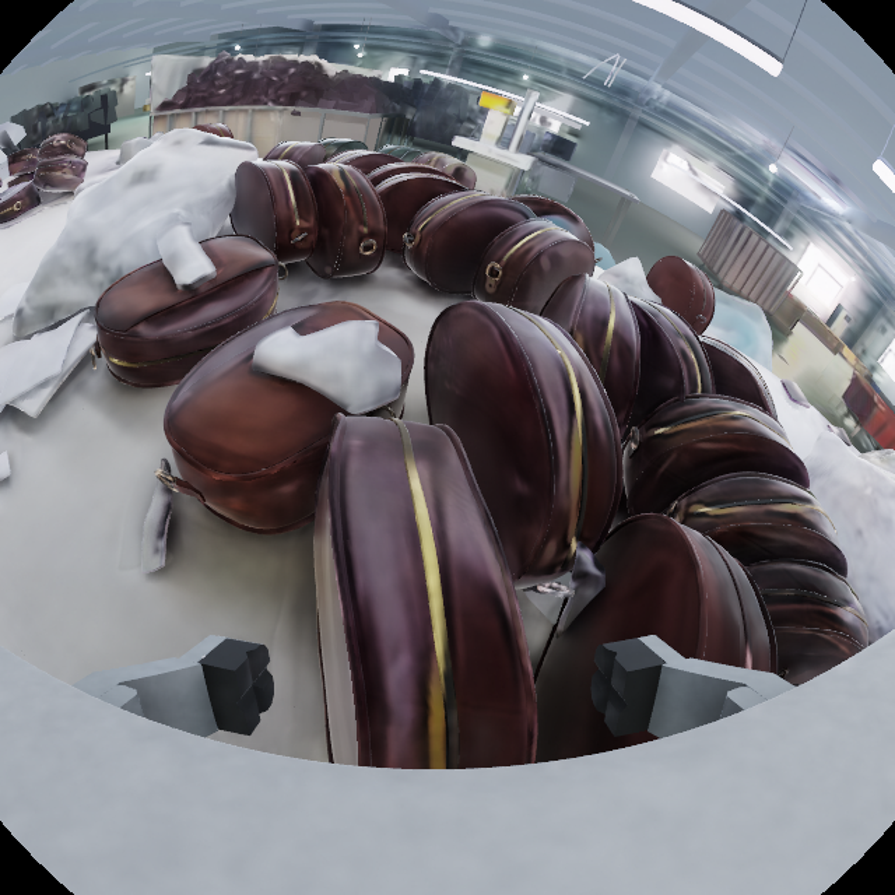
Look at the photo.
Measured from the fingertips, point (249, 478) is 7 in away.
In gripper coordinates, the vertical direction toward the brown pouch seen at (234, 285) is up.
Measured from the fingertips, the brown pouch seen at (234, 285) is 17 in away.
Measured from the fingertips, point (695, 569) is 6 in away.
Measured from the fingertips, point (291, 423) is 8 in away.
